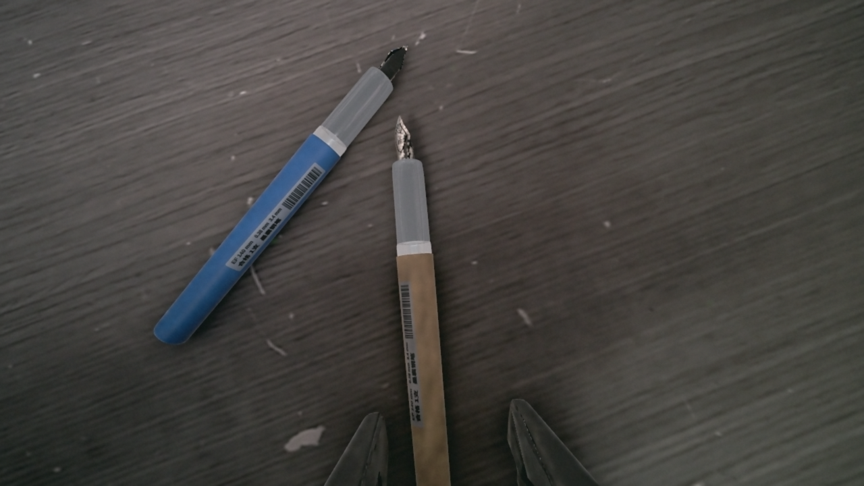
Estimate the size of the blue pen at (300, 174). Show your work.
True span ≈ 12.6 cm
Edges: (162, 341), (408, 46)
Apparent span = √((408 - 162)² + (341 - 46)²) = 384 px
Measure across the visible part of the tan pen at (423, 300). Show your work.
True span ≈ 1.1 cm
Edges: (400, 302), (436, 299)
Apparent span = √((436 - 400)² + (302 - 299)²) = 36 px
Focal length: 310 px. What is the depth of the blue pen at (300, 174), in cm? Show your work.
Depth = focal length × true span / apparent span = 310 × 12.6 / 384 = 10.2 cm
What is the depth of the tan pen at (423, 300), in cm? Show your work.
Depth = focal length × true span / apparent span = 310 × 1.1 / 36 = 9.5 cm
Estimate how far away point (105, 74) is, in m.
0.116
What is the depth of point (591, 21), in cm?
11.7
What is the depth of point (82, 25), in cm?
11.9
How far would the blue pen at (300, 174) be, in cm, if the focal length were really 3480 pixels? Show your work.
Depth = focal length × true span / apparent span = 3480 × 12.6 / 384 = 114.2 cm
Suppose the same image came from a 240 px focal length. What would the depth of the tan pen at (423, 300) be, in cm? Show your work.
Depth = focal length × true span / apparent span = 240 × 1.1 / 36 = 7.3 cm
